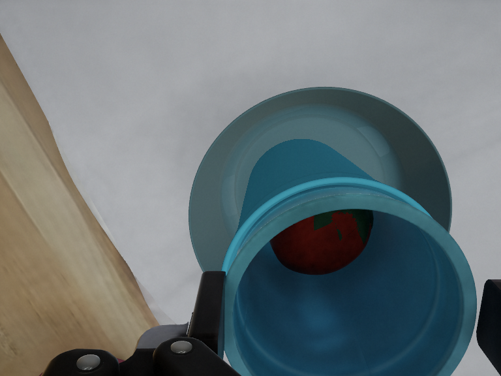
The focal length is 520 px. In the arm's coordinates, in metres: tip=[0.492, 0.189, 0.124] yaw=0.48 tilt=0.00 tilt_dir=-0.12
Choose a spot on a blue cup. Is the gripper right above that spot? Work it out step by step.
Blue cup: pixel (286, 164)
Spot straight below the gripper: (327, 236)
Offset right in the image ≈ -0.017 m
Offset up in the image ≈ 0.028 m
Image right, in the arm's axes = (cos(yaw), sin(yaw)) = (cos(0.48), sin(0.48)) = (0.887, 0.462)
Image up, in the arm's axes = (-sin(yaw), cos(yaw)) = (-0.462, 0.887)
Move = offset right × image right + offset up × image up = -0.017 × (0.887, 0.462) + 0.028 × (-0.462, 0.887) = (-0.028, 0.017) m
New position = tip + move = (0.492, 0.189) + (-0.028, 0.017) = (0.464, 0.206) m
Length of the move = √((-0.028)² + 0.017²) = 0.033 m
Lined up (within 0.02 m)? 0.033 ≥ 0.02, so no
